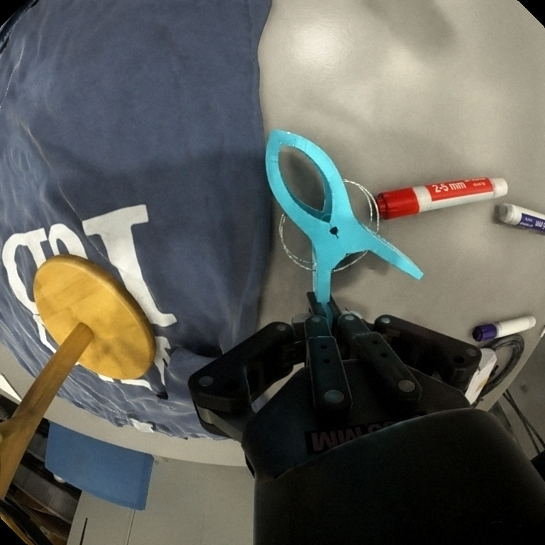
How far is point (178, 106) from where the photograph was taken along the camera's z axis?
12.8cm

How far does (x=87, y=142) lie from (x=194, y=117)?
0.088 m

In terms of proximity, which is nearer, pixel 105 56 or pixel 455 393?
pixel 455 393

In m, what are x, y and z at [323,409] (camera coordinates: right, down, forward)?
(0.015, 0.041, 0.066)

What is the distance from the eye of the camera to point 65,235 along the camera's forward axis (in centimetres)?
16.9

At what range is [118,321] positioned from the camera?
200 mm

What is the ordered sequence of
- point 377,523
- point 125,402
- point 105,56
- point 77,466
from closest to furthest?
point 377,523 < point 105,56 < point 125,402 < point 77,466

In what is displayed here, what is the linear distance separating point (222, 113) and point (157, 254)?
11.3 centimetres

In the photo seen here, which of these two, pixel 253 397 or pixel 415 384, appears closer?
pixel 415 384

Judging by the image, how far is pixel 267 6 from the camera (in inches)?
3.68

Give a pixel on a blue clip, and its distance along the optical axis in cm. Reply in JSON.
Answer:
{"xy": [334, 240], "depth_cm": 12.9}

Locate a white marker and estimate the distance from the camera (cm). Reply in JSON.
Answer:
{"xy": [512, 328], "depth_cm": 20.2}

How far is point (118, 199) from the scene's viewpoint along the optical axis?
0.158 metres

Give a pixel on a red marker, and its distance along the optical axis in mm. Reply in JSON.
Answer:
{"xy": [449, 199], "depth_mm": 138}

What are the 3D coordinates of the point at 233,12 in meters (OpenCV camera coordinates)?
(-0.024, -0.162, 0.096)

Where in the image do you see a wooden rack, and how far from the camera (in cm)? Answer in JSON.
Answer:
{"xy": [79, 284], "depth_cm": 18.2}

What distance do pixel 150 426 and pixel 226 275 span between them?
0.323m

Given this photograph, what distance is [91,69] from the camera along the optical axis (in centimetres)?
10.5

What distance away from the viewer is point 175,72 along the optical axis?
116mm

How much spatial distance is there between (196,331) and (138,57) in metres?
0.227

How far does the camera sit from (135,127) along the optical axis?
0.133 metres
